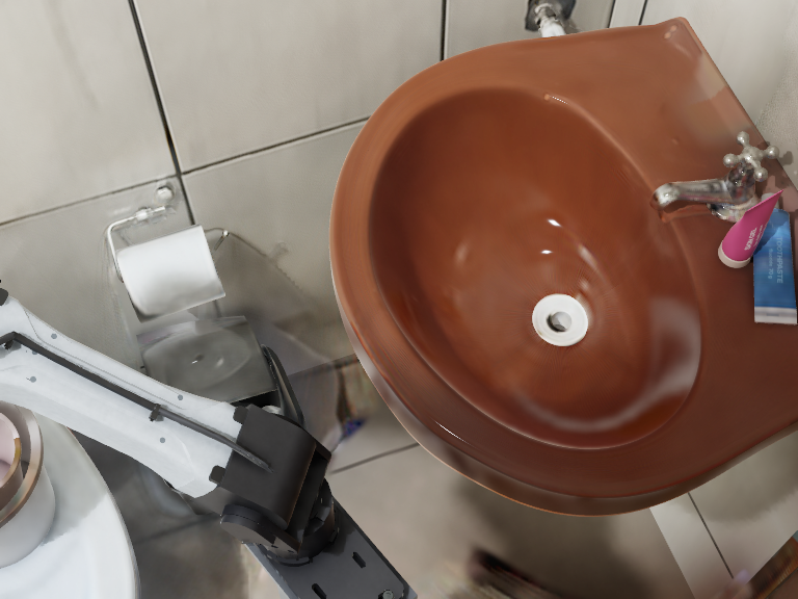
Question: will need to grip the white toilet paper roll, how wide is it
Answer: 0.104 metres

Question: What distance is the white toilet paper roll from the camera at?
Answer: 1.425 metres

